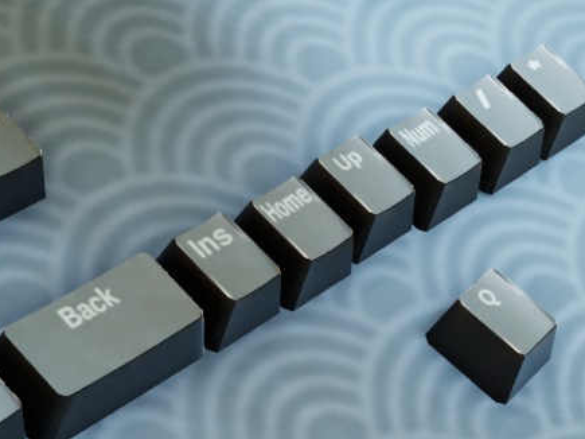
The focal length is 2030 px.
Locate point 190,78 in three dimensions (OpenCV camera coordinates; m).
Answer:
(-0.018, -0.025, 0.364)

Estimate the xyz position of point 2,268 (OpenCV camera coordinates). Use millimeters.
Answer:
(-46, 8, 319)

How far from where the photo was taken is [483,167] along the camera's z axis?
0.372 meters

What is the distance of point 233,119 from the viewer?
36.2 centimetres

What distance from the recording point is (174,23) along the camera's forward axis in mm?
372

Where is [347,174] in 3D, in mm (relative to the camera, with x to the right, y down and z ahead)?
(10, -8, 350)

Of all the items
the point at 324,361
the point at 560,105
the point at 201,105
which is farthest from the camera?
the point at 560,105

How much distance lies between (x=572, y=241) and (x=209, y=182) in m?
0.072

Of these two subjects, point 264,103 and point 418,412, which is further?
point 264,103

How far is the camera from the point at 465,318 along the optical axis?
34.0cm

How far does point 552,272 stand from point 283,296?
0.190ft

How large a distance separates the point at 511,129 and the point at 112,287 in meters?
0.095

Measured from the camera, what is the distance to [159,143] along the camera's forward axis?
35.1 centimetres

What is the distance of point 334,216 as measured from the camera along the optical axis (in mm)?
342

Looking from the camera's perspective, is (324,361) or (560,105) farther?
(560,105)

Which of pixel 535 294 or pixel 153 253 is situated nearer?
pixel 153 253

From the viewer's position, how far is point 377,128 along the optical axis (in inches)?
14.75

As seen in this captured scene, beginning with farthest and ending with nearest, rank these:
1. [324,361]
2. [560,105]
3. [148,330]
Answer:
[560,105], [324,361], [148,330]

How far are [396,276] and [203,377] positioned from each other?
0.047m

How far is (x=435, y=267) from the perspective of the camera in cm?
35.7

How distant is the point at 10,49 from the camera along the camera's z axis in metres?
0.351

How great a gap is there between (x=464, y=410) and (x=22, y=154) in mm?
85
